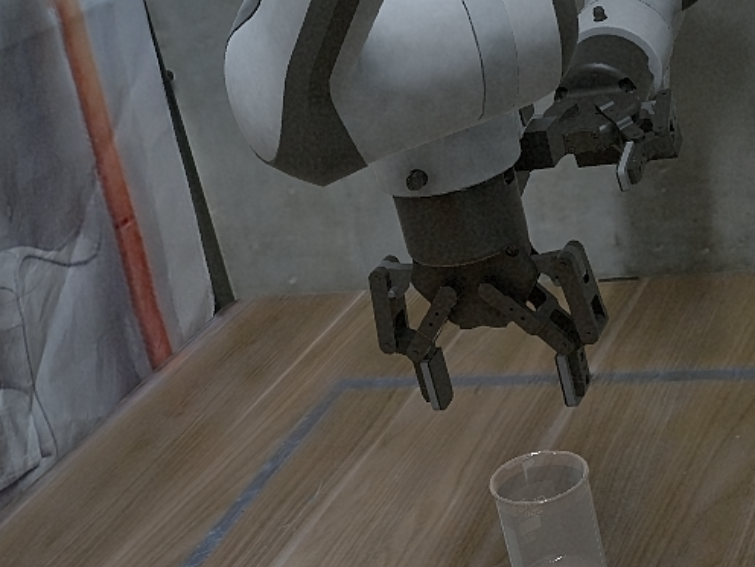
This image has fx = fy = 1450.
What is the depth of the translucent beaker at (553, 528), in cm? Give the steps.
Physical size ~ 6.9 cm
Edges: (503, 538), (598, 521)
Size in pixels = sqrt((598 - 503)**2 + (538 - 521)**2) = 97 px
Distance from the camera = focal length * physical size / size in pixels = 1450 * 6.9 / 97 = 103.1 cm
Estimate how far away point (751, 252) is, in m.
1.49
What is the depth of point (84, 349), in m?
1.52
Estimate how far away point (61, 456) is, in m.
1.48
